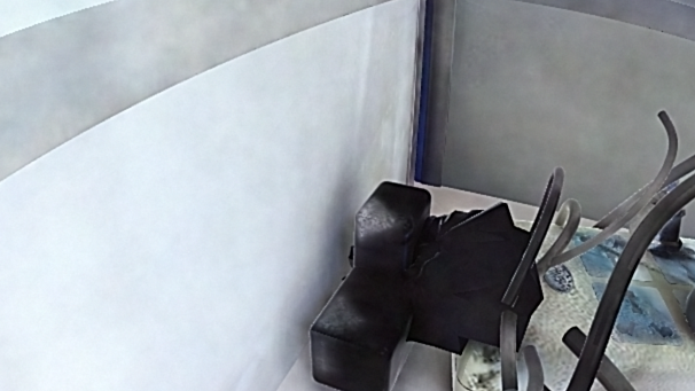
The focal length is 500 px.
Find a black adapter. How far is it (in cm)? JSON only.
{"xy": [383, 312], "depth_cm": 17.9}
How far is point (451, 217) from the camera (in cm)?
18.6
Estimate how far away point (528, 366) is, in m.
0.124
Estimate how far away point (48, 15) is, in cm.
6.0
